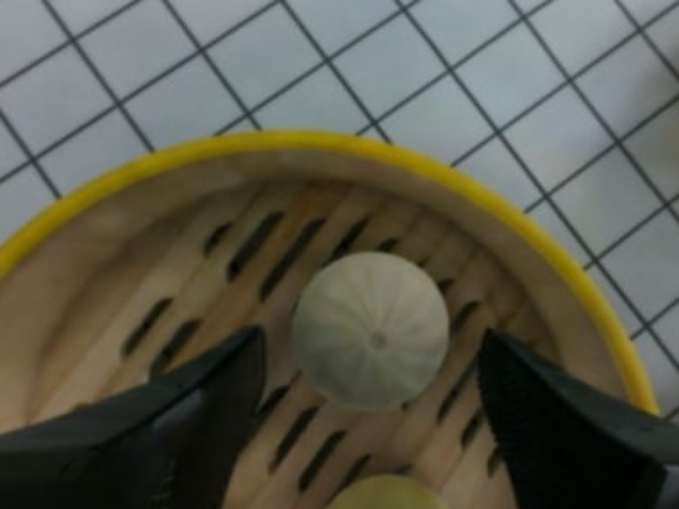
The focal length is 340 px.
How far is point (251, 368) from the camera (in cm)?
9.9
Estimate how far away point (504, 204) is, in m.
0.10
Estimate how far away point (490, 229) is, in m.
0.12
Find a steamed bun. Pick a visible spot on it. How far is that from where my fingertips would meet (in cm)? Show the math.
Where the fingertips would meet: at (373, 349), depth ≈ 11.6 cm
Steamed bun: at (340, 343), depth ≈ 9.6 cm
Ahead = object depth - fingertip depth = 9.6 - 11.6 = -2.0 cm
Right of the fingertips ≈ -0.9 cm
Down from the fingertips ≈ -0.7 cm
Distance = √(ahead² + right² + down²) = √((-2.0)² + (-0.9)² + (-0.7)²) = 2.3 cm
